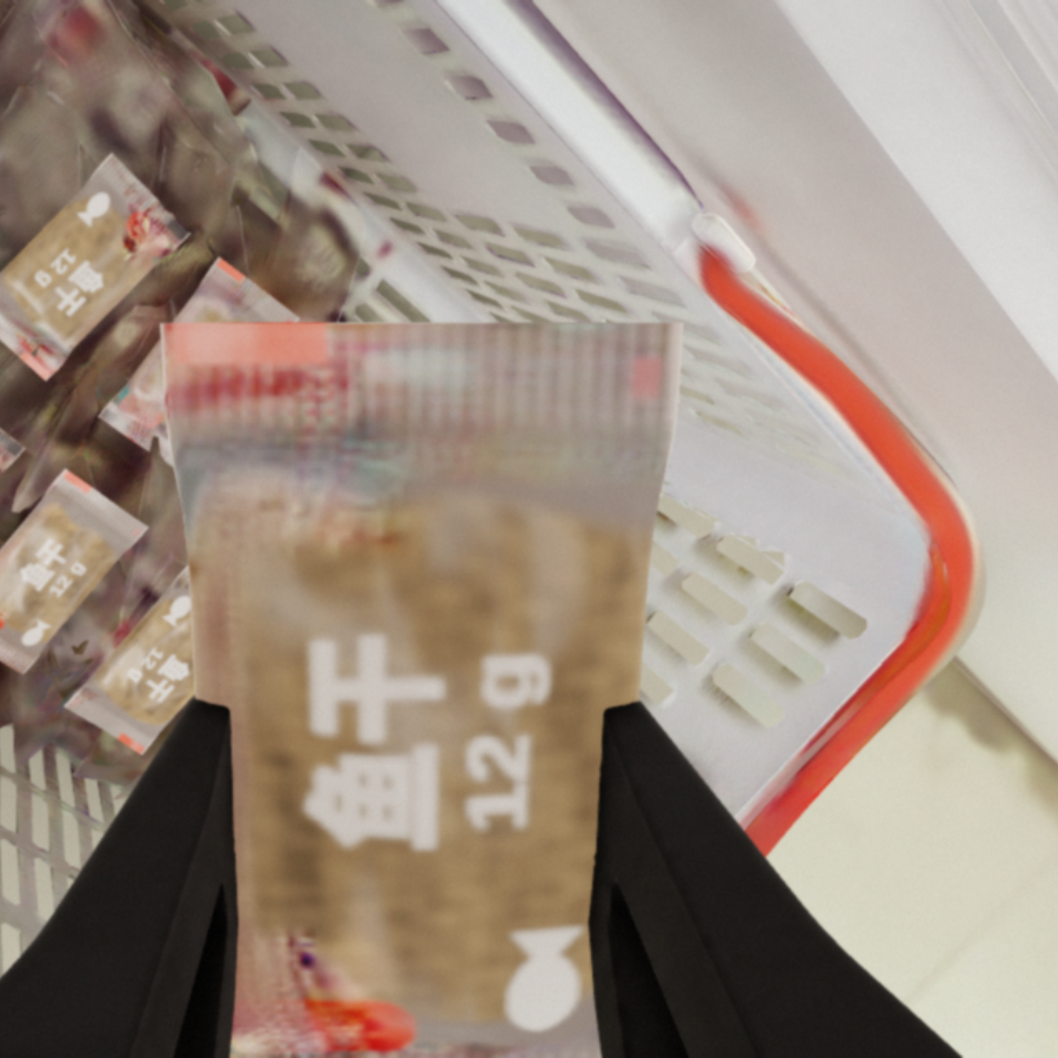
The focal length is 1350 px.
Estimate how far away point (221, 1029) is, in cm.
10.2
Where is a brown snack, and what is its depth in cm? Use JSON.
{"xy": [64, 542], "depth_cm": 48.2}
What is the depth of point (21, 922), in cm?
46.2
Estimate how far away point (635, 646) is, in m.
0.105
